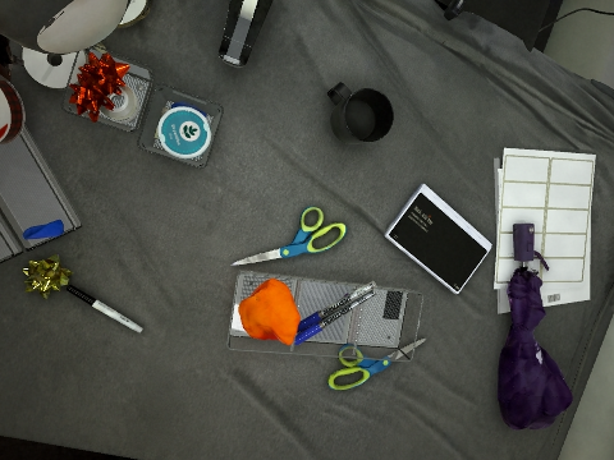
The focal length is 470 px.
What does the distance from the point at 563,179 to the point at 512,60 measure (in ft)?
0.86

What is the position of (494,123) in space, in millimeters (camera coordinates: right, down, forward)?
(361, -206, 875)

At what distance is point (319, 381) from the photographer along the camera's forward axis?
0.86 m

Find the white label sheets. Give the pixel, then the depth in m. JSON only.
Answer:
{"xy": [536, 182], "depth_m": 0.902}

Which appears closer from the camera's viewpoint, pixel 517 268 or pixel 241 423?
pixel 241 423

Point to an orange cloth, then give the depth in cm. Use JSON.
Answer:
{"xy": [270, 322], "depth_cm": 76.6}

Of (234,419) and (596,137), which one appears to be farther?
(596,137)

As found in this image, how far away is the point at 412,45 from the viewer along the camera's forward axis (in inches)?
32.35

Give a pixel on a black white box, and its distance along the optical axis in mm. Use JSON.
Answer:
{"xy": [440, 253], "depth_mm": 863}

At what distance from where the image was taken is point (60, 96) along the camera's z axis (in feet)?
2.38

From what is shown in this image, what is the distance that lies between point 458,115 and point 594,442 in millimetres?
727

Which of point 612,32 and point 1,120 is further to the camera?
point 612,32

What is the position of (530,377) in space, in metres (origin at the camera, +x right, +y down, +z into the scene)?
(0.432, 0.285, 0.875)

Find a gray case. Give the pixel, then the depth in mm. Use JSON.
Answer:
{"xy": [18, 166], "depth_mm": 720}

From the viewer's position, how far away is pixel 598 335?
979 mm

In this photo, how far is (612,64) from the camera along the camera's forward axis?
48.72 inches

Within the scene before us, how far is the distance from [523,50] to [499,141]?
0.582ft

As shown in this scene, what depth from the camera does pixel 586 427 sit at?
954mm

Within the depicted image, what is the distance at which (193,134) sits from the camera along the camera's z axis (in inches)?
28.47

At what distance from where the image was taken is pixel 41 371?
0.77 meters

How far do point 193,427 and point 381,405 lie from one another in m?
0.35
